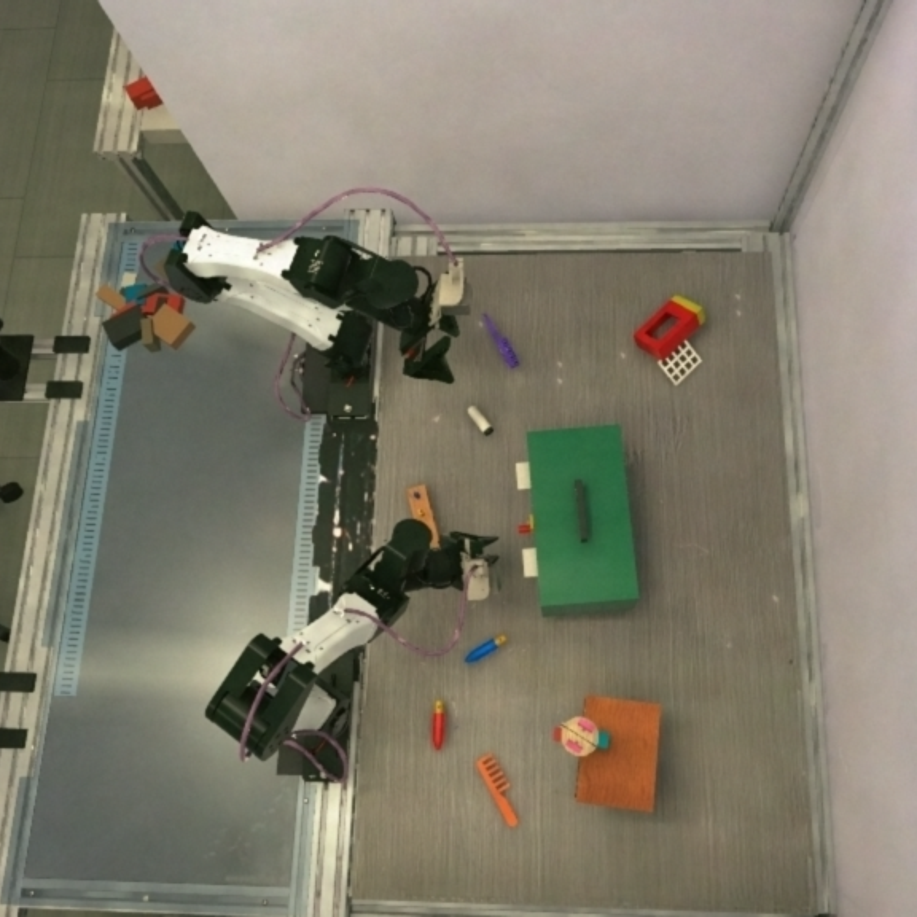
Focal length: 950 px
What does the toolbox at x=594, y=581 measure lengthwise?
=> around 0.30 metres
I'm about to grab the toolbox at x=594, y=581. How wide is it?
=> around 0.18 metres
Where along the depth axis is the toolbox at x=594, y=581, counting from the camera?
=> around 1.44 metres
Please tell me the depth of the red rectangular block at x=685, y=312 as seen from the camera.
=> around 1.65 metres
